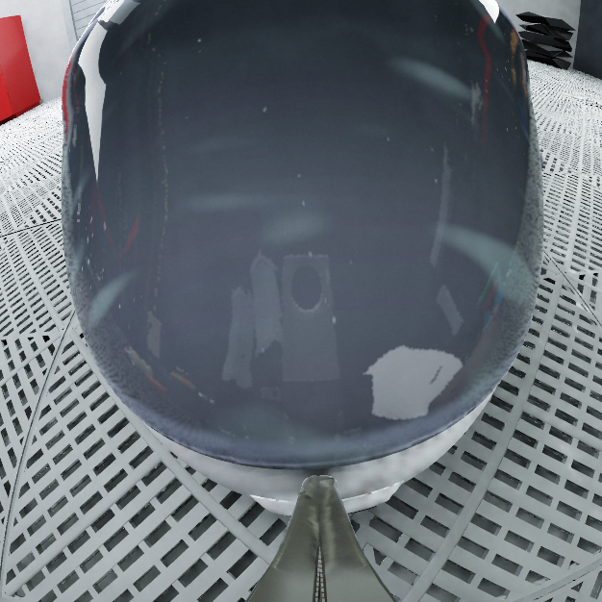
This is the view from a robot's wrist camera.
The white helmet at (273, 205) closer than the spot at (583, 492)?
Yep

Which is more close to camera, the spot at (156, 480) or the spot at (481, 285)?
spot at (481, 285)

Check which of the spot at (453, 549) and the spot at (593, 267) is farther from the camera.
spot at (593, 267)

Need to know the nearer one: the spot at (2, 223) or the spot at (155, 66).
spot at (155, 66)

